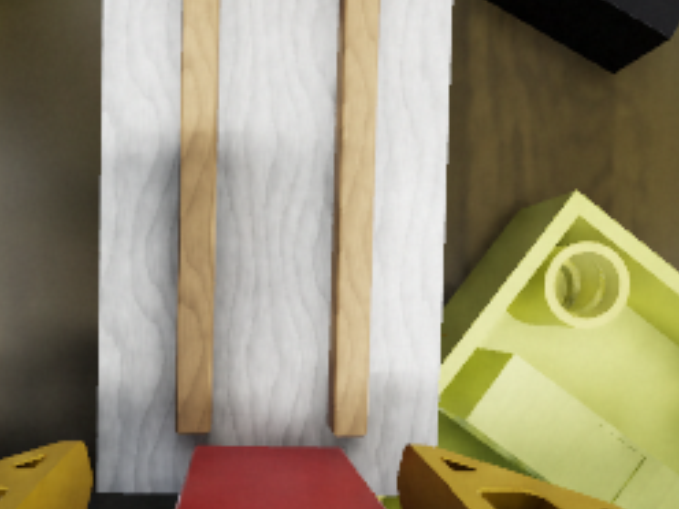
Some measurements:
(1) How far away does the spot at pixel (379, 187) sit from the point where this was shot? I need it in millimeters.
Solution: The camera is 128 millimeters from the spot at pixel (379, 187).
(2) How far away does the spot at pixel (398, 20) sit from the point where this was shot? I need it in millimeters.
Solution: The camera is 137 millimeters from the spot at pixel (398, 20).
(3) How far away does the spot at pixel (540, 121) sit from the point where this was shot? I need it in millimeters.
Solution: The camera is 218 millimeters from the spot at pixel (540, 121).
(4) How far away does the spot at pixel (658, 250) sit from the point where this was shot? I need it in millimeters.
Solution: The camera is 225 millimeters from the spot at pixel (658, 250).
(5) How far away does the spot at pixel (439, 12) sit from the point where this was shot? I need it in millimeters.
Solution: The camera is 140 millimeters from the spot at pixel (439, 12).
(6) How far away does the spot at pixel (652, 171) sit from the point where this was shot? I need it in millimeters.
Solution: The camera is 229 millimeters from the spot at pixel (652, 171).
